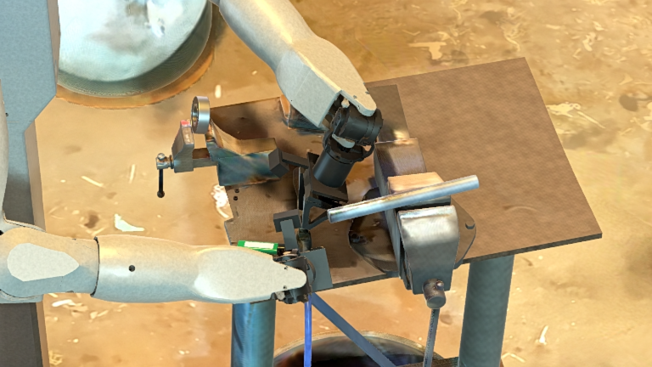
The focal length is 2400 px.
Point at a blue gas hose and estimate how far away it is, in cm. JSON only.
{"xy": [306, 354], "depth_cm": 399.3}
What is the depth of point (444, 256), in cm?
391.1
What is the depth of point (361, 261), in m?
4.075
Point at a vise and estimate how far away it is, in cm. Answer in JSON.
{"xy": [419, 233], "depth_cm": 389.4}
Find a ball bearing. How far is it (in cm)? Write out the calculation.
Location: (201, 107)
Edges: (200, 96), (200, 134)
Apparent size = 134 - 96 = 38 px
Real size ≈ 6.5 cm
Depth = focal length × real size / apparent size = 2400 × 6.5 / 38 = 410.5 cm
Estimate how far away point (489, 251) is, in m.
4.086
